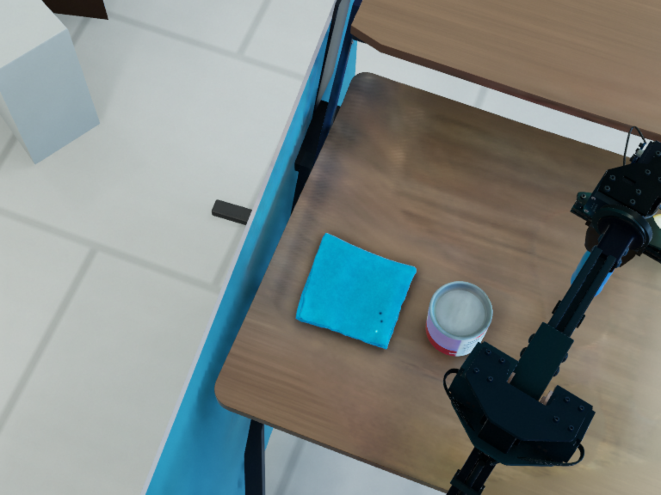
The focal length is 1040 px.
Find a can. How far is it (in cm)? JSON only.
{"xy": [456, 311], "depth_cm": 108.8}
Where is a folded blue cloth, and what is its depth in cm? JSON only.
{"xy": [357, 287], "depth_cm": 113.9}
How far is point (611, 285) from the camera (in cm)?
115.6
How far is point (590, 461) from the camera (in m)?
1.070
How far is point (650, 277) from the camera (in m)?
1.162
